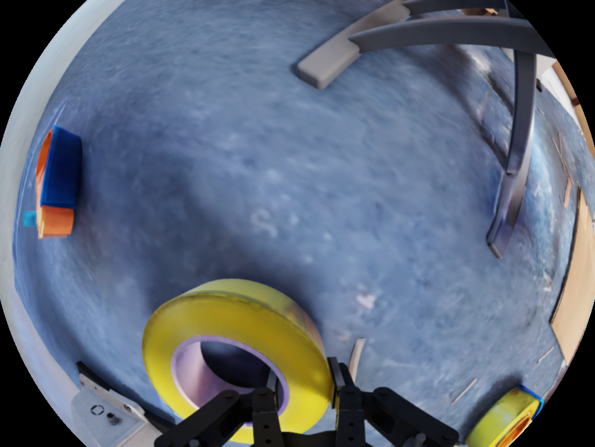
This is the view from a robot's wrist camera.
Need to know the nearer one: the point at (286, 408) or the point at (293, 255).
The point at (286, 408) is in front.
Which of these is closer to the viewer: the tape dispenser at pixel (63, 183) or the low stool at pixel (397, 33)?
The low stool, it seems.
Give me the direct distance from the yellow tape roll at pixel (262, 319) to the tape dispenser at pixel (63, 183).
About 30.2 cm, straight-line.
How much distance separates the camera from the yellow tape roll at pixel (262, 319)?
About 10.6 cm.
Camera distance of the point at (278, 341)?
Somewhere near 10.5 cm.
what depth is the point at (175, 364) at
It's about 10.3 cm away.
